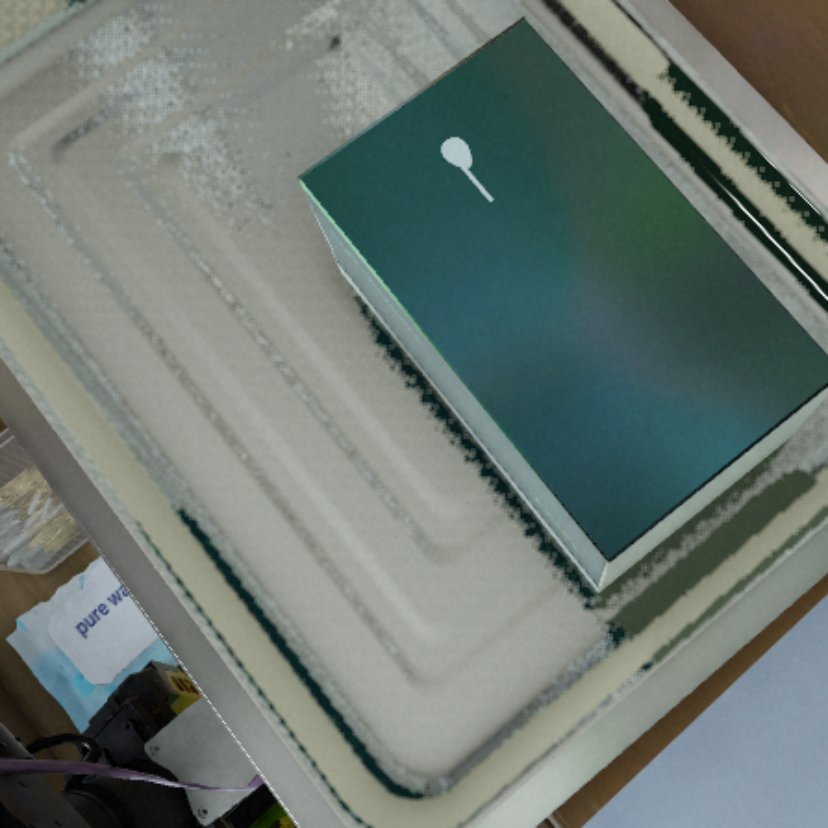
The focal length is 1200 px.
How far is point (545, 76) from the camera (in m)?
0.36
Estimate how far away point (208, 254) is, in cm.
42.6
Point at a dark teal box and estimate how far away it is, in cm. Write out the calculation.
Location: (554, 265)
Edges: (409, 97), (726, 488)
Size in pixels = sqrt((726 - 409)**2 + (488 - 97)**2) = 503 px
True size ~ 14.6 cm
Distance = focal length * true size / size in pixels = 1200 * 14.6 / 503 = 34.8 cm
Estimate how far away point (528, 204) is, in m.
0.34
